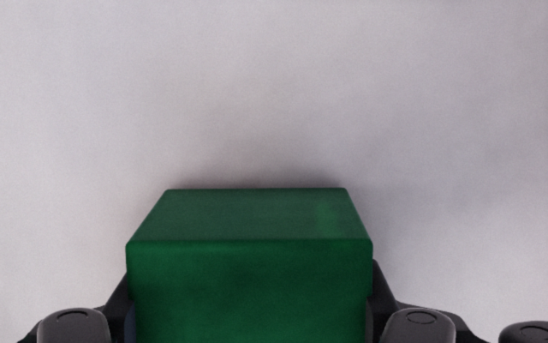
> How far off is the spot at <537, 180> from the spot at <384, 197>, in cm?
The direct distance between the spot at <384, 197> and the spot at <537, 180> works out to 4.2 cm.
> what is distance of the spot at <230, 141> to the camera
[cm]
Measured from the camera, the spot at <230, 141> is 17.9 cm away.
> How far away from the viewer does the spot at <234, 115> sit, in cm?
The photo places the spot at <234, 115> at a depth of 17.7 cm.
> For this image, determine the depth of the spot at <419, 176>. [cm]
Relative to the camera, the spot at <419, 176> sits at a depth of 18.0 cm.
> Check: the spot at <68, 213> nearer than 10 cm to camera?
No.
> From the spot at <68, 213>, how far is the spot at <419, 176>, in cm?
A straight line from the spot at <68, 213> to the spot at <419, 176> would be 9.7 cm long.
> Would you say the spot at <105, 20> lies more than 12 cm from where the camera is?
Yes.
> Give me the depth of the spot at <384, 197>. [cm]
The depth at the spot at <384, 197> is 18.1 cm.
